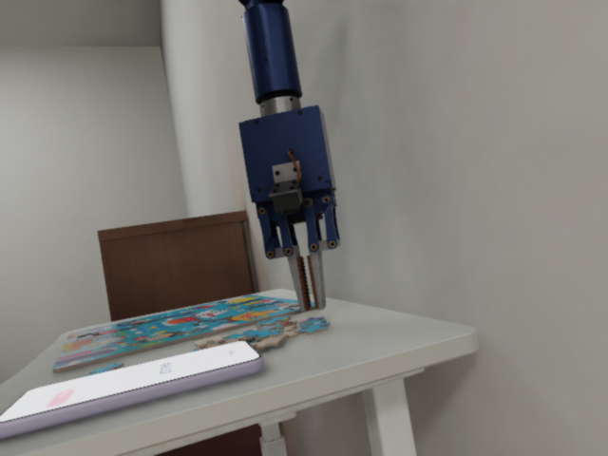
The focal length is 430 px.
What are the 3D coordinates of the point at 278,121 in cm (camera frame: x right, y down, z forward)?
(-2.4, -10.4, 41.9)

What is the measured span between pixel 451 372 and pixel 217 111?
3.823 feet

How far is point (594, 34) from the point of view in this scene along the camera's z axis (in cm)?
21.4

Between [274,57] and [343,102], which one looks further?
[343,102]

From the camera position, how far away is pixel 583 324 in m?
0.243

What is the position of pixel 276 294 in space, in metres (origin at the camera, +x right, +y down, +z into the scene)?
(-0.050, 0.122, 0.799)

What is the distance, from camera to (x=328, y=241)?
16.32 inches

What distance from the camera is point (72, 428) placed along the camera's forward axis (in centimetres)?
25.4

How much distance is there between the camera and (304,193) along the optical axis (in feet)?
1.379

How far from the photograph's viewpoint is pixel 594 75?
0.712 feet

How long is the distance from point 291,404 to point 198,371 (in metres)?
0.069

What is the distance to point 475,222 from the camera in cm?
31.5

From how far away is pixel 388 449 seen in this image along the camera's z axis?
340 mm

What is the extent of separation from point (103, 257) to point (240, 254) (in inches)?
12.95

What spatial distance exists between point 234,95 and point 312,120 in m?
0.712

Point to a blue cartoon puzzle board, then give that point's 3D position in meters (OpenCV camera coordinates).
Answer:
(101, 341), at (-0.254, 0.142, 0.541)

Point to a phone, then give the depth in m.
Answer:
(63, 408), 0.264 m

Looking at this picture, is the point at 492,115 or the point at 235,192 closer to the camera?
the point at 492,115

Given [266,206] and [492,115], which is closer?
[492,115]
